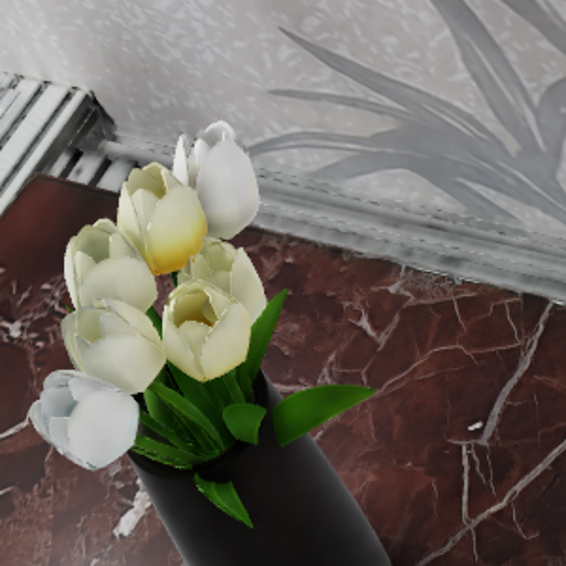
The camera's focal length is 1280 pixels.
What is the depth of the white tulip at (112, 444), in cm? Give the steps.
Real span ≈ 2.9 cm
Endpoints: (98, 469), (136, 402)
Apparent span = sqrt((136 - 98)^2 + (469 - 402)^2) = 77 px
Distance = focal length * real span / apparent span = 1280 * 2.9 / 77 = 48.2 cm
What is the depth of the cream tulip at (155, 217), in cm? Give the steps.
Real span ≈ 3.9 cm
Endpoints: (121, 192), (199, 250)
Apparent span = sqrt((199 - 121)^2 + (250 - 192)^2) = 97 px
Distance = focal length * real span / apparent span = 1280 * 3.9 / 97 = 51.5 cm
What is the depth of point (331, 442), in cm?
78.1
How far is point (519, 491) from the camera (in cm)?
72.9
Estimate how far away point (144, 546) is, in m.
0.772
